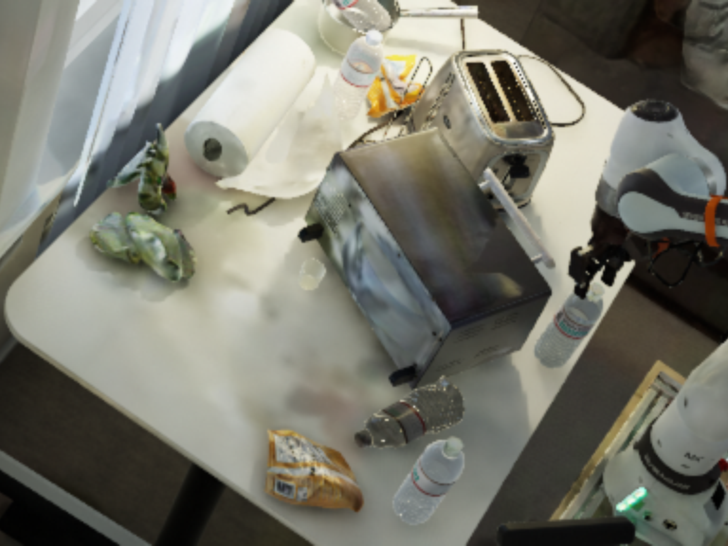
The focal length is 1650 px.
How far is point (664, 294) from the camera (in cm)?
395.5
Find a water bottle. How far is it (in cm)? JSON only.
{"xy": [363, 63], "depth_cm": 283.8}
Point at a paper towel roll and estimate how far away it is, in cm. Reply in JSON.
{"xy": [260, 76], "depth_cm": 279.4}
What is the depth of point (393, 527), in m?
2.488
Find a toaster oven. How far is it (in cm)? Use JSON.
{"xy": [410, 272], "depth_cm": 253.9}
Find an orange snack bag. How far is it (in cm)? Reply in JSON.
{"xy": [292, 476], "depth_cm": 244.6}
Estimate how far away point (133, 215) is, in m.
2.645
